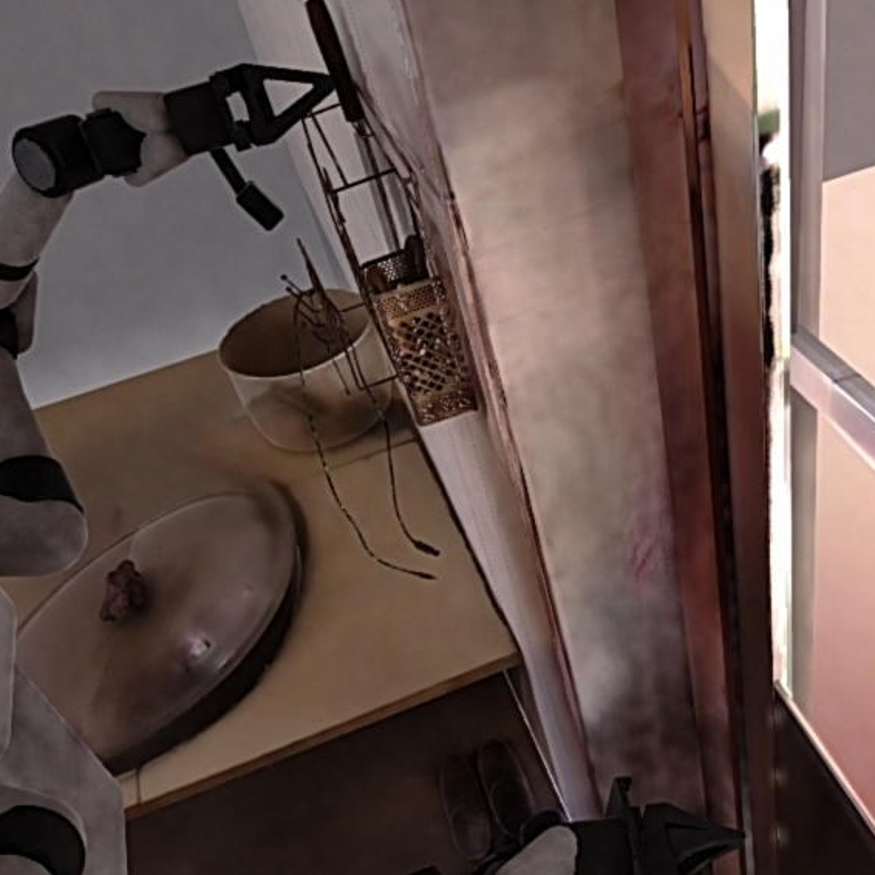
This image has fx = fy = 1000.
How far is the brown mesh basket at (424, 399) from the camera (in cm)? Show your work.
Real span ≈ 15.8 cm
Edges: (392, 252), (449, 418)
Span in the image = √((449 − 392)² + (418 − 252)²) = 176 px
Depth = focal length × real span ÷ span in the image = 1000 × 15.8 ÷ 176 = 89.8 cm
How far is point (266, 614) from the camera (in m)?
1.675
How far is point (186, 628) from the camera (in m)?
1.616
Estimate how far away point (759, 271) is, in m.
0.781
